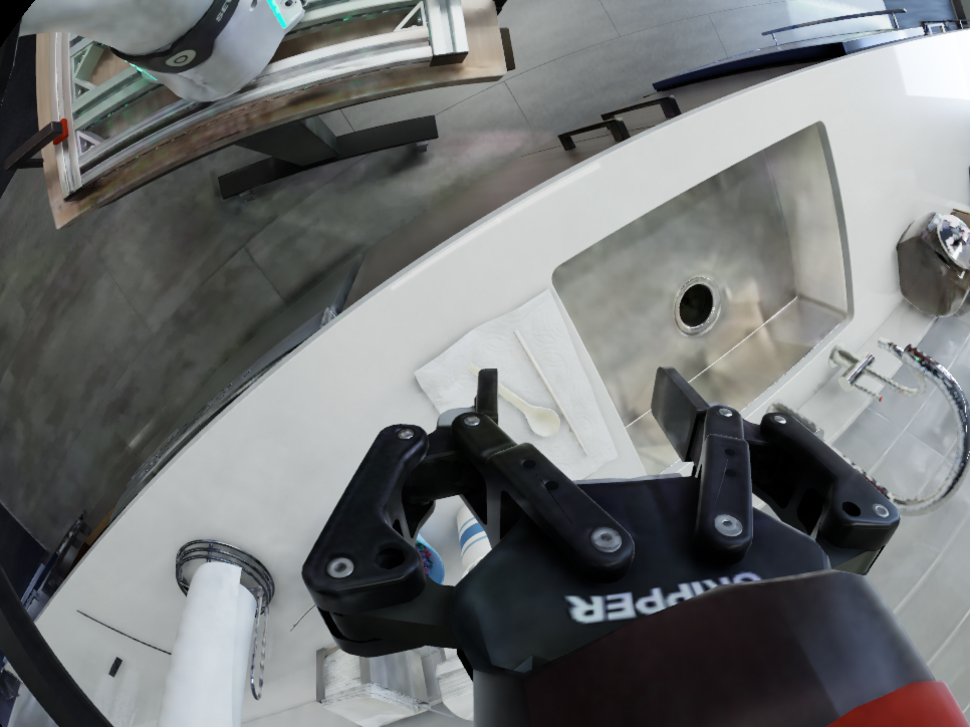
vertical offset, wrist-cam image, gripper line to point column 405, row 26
up 10.7 inches

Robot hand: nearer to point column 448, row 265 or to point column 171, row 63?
point column 448, row 265

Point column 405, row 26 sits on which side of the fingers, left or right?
left

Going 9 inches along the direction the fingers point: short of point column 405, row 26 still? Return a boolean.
true

